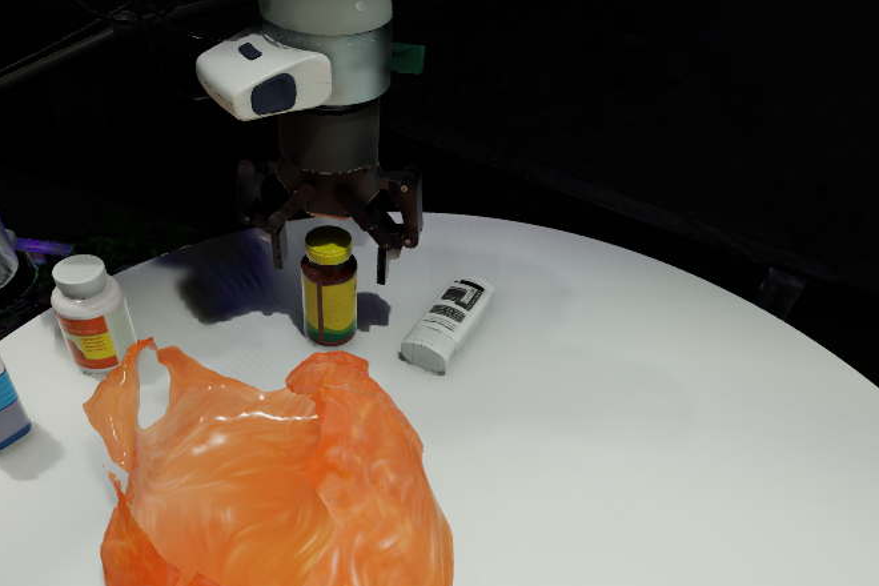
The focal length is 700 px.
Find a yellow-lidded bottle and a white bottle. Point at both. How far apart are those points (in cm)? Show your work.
Yellow-lidded bottle: pixel (322, 284), depth ≈ 59.9 cm
White bottle: pixel (96, 350), depth ≈ 59.4 cm
Difference across the image ≈ 20.0 cm
Depth difference = 59.9 − 59.4 = 0.5 cm
Total distance = √(difference across the image² + depth difference²) = √(20.0² + 0.5²) = 20.0 cm
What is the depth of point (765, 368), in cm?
66.8
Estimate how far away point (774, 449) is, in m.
0.60
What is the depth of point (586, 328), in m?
0.70
